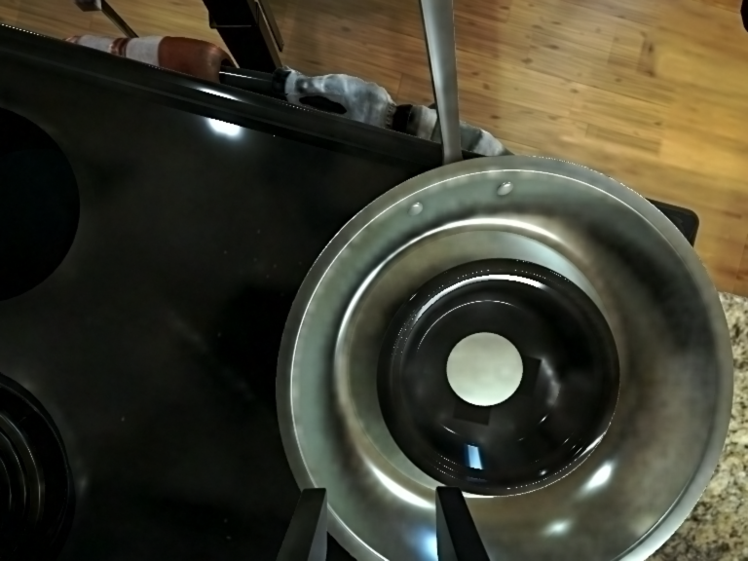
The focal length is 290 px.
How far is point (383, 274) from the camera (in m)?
0.239
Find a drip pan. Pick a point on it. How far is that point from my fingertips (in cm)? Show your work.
Where the fingertips would meet: pixel (380, 514), depth ≈ 8.9 cm
Drip pan: pixel (561, 418), depth ≈ 23.2 cm
Forward = object depth − fingertip depth = 23.2 − 8.9 = 14.3 cm
Right of the fingertips ≈ 14.9 cm
Down from the fingertips ≈ 3.9 cm
Straight-line distance = √(forward² + right² + down²) = √(14.3² + 14.9² + 3.9²) = 21.0 cm
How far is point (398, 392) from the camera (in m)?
0.216
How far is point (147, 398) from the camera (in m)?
0.250
